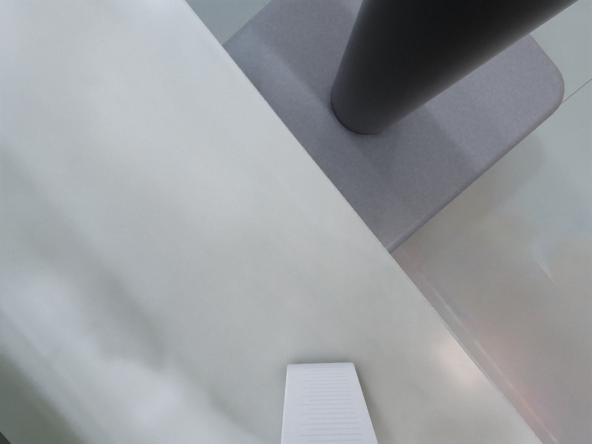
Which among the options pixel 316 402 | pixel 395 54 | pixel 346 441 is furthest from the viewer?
pixel 395 54

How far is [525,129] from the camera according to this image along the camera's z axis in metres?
0.784

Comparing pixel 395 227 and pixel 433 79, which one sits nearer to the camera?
pixel 433 79

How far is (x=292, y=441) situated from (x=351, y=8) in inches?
29.41

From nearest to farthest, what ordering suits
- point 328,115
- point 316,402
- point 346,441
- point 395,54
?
1. point 346,441
2. point 316,402
3. point 395,54
4. point 328,115

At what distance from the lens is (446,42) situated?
0.309 meters

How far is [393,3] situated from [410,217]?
51.7cm

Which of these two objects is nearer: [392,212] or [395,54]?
[395,54]

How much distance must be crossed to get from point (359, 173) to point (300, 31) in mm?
264

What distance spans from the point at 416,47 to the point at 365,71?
136 mm

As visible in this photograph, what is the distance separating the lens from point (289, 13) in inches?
30.26

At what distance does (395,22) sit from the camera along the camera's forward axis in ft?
1.089

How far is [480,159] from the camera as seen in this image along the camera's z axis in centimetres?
78.6

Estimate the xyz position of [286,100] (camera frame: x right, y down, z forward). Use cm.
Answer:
(-1.7, -21.2, 77.9)

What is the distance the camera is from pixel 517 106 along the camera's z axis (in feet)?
2.560

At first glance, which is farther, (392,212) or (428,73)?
(392,212)

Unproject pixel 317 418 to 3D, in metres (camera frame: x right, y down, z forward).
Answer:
(0.010, 0.089, 0.204)

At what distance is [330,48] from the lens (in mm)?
773

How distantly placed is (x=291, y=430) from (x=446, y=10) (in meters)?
0.249

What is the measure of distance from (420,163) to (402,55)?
44.1cm

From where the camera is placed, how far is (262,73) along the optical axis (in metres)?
0.775

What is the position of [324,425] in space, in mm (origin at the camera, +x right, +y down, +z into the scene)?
(13, 90, 197)

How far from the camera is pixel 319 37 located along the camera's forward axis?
2.531ft
